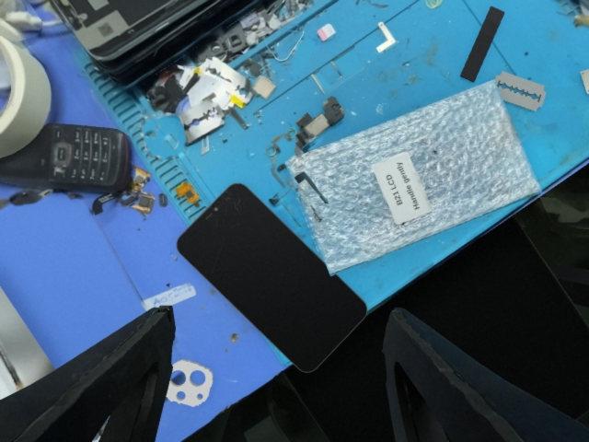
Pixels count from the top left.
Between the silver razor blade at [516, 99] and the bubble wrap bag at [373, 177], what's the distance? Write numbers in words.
One hundred twenty-nine millimetres
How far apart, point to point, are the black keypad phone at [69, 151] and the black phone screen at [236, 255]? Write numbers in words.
One hundred forty-four millimetres
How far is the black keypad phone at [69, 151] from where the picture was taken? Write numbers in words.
Two hundred fifty millimetres
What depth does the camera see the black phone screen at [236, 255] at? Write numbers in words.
Two hundred fifty-eight millimetres
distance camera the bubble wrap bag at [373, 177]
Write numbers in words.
Two hundred fifty-nine millimetres
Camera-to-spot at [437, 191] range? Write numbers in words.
Two hundred sixty millimetres
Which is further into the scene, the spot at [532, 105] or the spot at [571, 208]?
The spot at [571, 208]
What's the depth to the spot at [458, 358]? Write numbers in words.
Sixty-five millimetres
